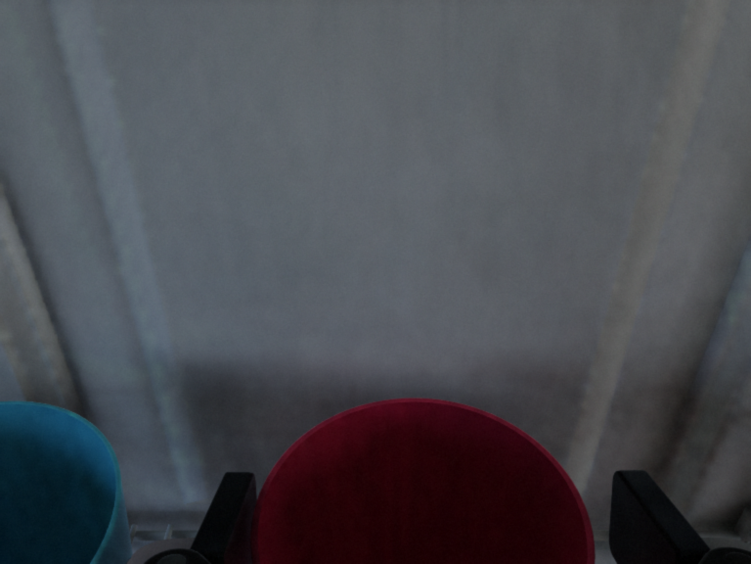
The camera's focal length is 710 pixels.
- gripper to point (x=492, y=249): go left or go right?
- Right, no doubt.
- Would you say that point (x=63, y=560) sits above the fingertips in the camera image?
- No.
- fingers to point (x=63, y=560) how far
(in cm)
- Something like 12.1 cm.
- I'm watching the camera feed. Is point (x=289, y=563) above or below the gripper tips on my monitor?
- Point (x=289, y=563) appears below the gripper tips in the photo.
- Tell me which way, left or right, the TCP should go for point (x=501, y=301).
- right
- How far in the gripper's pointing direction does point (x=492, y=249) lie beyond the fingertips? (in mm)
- Something like 16 mm.
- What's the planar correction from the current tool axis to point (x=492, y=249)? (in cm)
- The gripper should go 1.7 cm right and 5.9 cm up.
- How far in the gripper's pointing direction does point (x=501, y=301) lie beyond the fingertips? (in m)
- Around 0.024 m forward.
